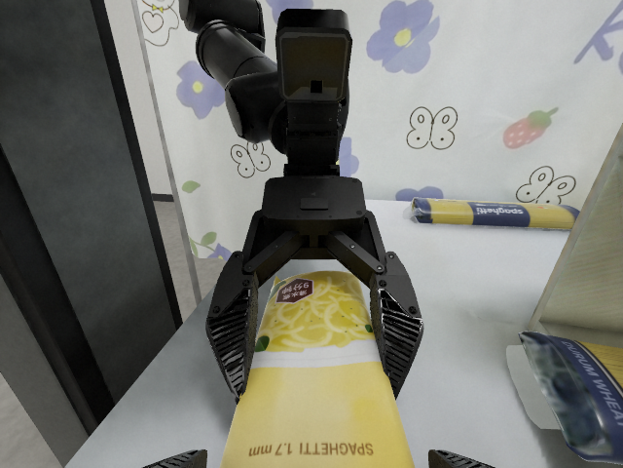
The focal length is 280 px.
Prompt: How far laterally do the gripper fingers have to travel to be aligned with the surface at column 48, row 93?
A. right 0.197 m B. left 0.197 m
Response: B

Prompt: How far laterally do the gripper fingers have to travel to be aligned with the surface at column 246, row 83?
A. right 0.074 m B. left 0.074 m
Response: B

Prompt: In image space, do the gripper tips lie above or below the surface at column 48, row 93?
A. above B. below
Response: B

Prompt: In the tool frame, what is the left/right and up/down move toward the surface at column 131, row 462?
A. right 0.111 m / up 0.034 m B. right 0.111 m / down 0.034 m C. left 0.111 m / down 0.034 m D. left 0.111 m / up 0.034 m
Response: C

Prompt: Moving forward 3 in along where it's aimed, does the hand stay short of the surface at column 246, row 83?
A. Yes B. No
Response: A

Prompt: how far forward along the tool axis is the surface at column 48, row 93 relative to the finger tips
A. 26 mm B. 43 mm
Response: B

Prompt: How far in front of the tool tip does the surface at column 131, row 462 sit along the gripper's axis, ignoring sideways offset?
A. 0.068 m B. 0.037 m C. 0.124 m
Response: B

